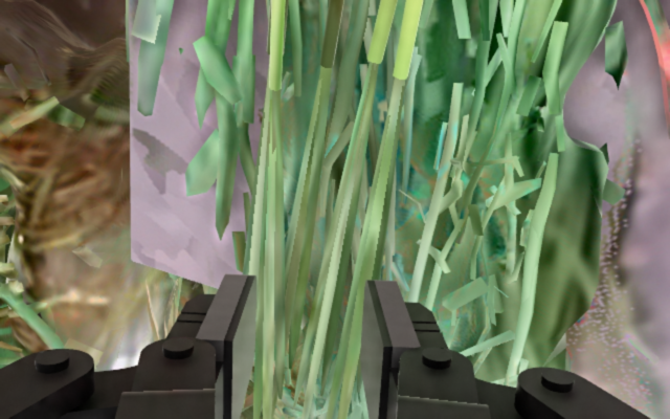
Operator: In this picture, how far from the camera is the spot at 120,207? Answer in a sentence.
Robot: The spot at 120,207 has a depth from the camera of 19.5 inches.
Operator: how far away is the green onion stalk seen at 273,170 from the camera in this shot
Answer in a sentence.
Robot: The distance from the camera to the green onion stalk seen at 273,170 is 11.1 inches.
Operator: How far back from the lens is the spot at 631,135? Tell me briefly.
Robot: The camera depth at the spot at 631,135 is 11.4 inches.
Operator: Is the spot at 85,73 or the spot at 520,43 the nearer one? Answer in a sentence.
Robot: Comparing the spot at 85,73 and the spot at 520,43, the smaller distance from the camera belongs to the spot at 520,43.
